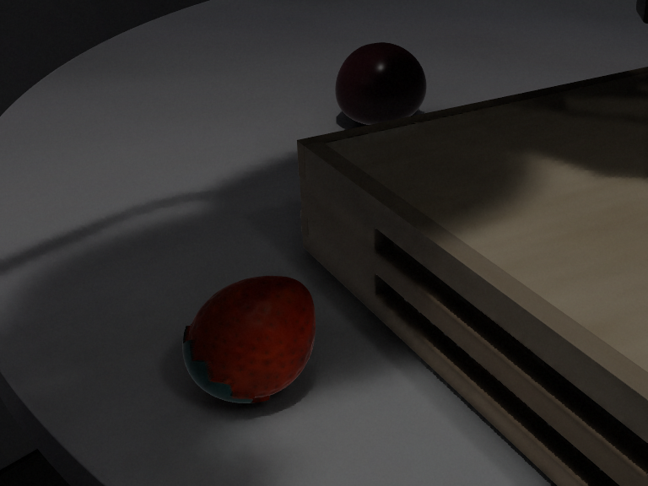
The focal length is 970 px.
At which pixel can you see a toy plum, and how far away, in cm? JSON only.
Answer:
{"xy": [369, 79], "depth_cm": 55.9}

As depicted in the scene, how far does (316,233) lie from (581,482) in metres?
0.177

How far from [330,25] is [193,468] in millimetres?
545

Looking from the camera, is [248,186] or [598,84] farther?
[248,186]

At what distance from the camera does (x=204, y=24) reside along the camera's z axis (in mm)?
814

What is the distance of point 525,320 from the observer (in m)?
0.294

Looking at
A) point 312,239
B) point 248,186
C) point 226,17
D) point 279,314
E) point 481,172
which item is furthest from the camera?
point 226,17

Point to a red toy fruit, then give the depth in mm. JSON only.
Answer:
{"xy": [245, 321], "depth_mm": 327}

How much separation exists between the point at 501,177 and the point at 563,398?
4.56 inches

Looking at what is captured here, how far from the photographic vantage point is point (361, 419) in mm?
336

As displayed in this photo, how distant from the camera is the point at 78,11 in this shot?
1.306m

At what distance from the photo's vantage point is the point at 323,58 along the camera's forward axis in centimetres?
71.6

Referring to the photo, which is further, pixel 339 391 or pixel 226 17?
pixel 226 17

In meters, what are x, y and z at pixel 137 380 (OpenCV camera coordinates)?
(-0.069, 0.051, 0.361)

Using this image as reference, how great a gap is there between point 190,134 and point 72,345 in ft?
0.753

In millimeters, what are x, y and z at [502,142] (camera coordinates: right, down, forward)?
(76, -43, 414)

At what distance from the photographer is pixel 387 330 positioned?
15.18 inches

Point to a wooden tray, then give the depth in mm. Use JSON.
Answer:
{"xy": [539, 264], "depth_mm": 318}

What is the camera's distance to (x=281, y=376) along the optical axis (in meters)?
0.332

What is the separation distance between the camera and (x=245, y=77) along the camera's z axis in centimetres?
68.3
